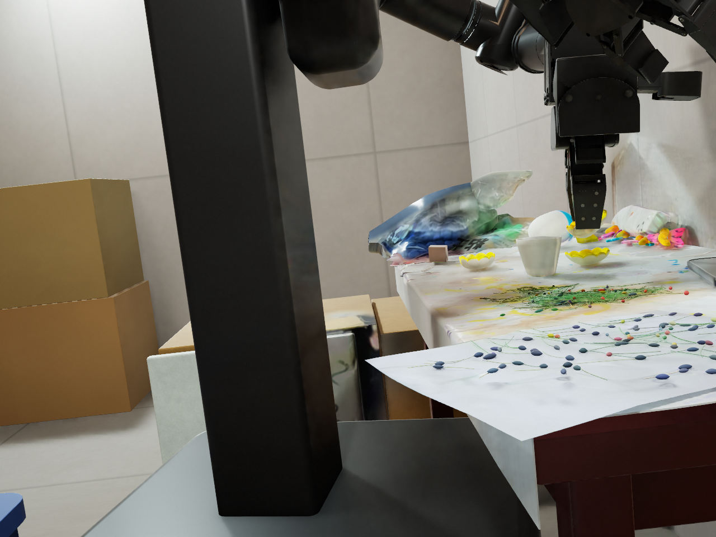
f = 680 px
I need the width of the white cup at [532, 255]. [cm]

Approximately 5.0 centimetres.

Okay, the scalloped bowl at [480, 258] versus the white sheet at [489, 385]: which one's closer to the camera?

The white sheet is closer.

